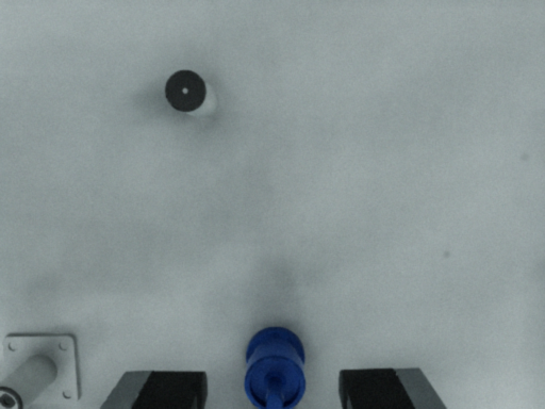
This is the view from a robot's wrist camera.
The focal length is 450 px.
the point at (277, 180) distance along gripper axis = 2.3 centimetres.
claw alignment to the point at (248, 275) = Left by 0.6 centimetres and up by 1.9 centimetres.
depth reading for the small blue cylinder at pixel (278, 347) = 9.9 centimetres.
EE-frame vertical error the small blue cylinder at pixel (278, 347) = Up by 0.5 centimetres.
